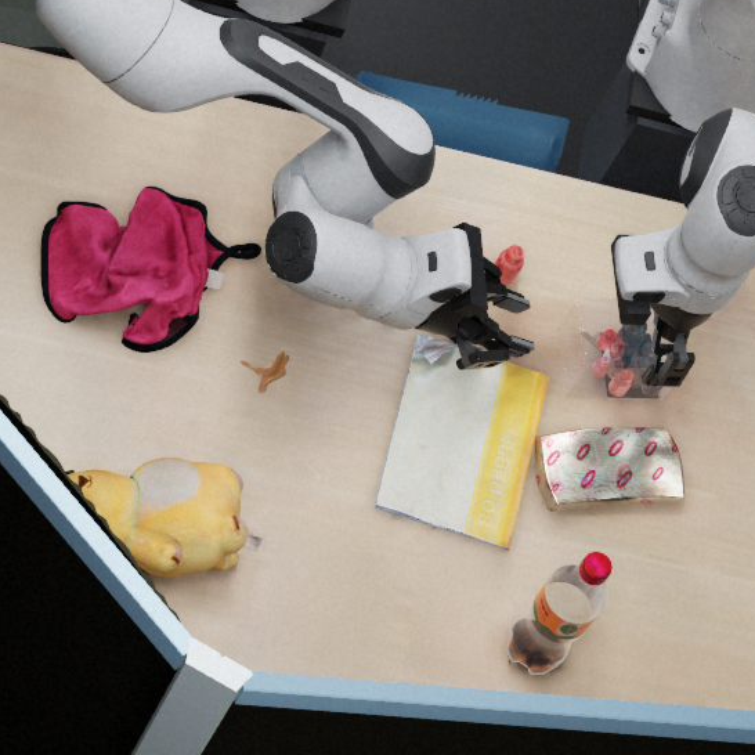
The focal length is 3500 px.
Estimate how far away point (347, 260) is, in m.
3.440
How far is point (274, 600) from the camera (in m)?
3.554
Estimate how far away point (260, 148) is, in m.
3.771
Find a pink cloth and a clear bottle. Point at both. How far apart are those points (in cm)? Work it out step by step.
Pink cloth: at (73, 249), depth ≈ 364.6 cm
Clear bottle: at (542, 643), depth ≈ 351.7 cm
Offset across the image ≈ 62.8 cm
Depth offset = 364.6 − 351.7 = 12.9 cm
Total distance = √(offset across the image² + depth offset²) = √(62.8² + 12.9²) = 64.1 cm
